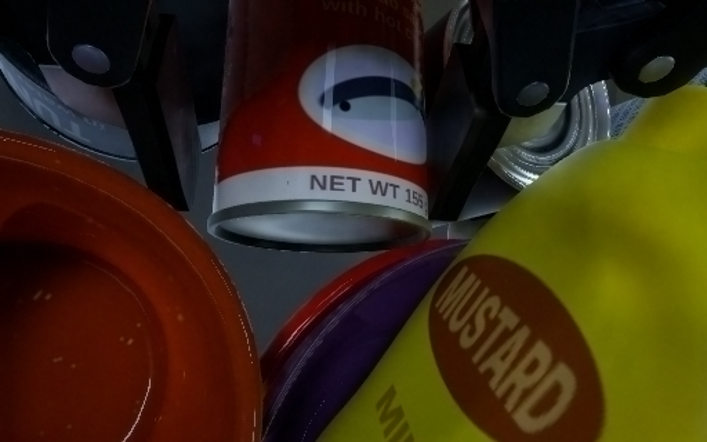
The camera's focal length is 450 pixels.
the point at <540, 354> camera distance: 3.2 in
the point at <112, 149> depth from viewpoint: 5.6 in
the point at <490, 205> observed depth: 5.6 in
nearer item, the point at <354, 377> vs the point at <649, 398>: The point at <649, 398>
